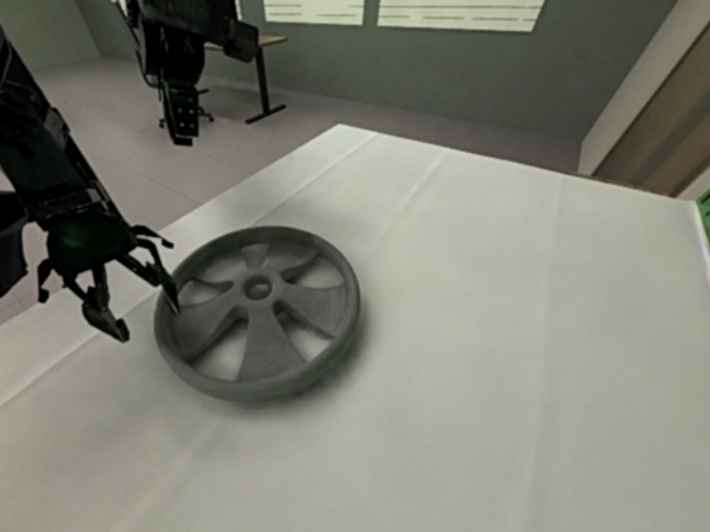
Q: Let me know the depth of the point at <311, 202>. (Unit: m) Round it.
A: 0.61 meters
Q: Which is nearer in depth, the point at <213, 291> or the point at <233, 303>?
A: The point at <233, 303>
Q: The point at <653, 283> — depth? (Unit: m) Round it.
A: 0.53 meters
